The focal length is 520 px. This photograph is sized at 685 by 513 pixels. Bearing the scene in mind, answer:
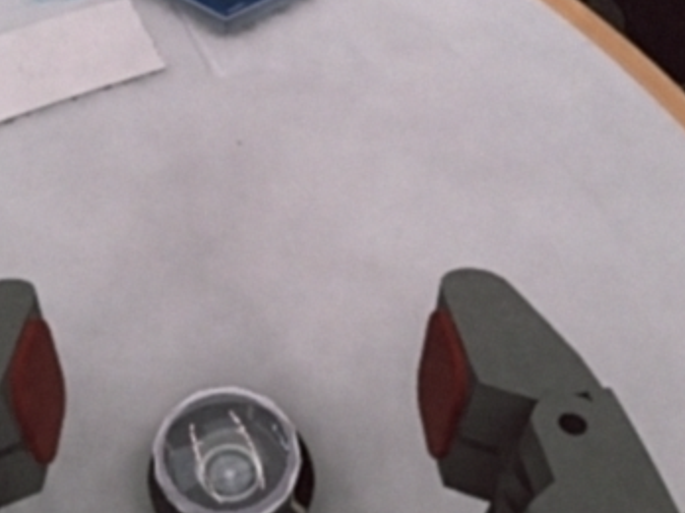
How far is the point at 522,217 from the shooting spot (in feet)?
0.846

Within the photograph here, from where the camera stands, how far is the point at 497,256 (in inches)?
9.52

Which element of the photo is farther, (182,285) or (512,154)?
(512,154)

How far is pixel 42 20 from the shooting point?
11.81 inches

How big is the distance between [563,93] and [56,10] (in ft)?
1.223

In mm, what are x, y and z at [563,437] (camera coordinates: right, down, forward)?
(40, 32, 82)

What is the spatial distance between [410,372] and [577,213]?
0.449ft

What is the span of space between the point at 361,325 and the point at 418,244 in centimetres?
5.0

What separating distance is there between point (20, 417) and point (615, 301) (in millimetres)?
251

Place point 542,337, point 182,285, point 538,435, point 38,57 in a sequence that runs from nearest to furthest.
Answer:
point 538,435, point 542,337, point 182,285, point 38,57

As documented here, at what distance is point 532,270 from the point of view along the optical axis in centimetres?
24.0

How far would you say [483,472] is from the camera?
10.7cm

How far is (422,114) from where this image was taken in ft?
0.949

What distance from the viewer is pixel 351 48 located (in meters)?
0.317

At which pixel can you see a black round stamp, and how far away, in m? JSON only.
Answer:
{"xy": [207, 466], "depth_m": 0.105}

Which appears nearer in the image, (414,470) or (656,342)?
(414,470)

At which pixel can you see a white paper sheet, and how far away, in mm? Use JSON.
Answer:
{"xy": [107, 40], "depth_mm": 291}

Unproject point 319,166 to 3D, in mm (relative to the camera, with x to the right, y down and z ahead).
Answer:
(-11, -45, 256)

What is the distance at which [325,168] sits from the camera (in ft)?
0.840
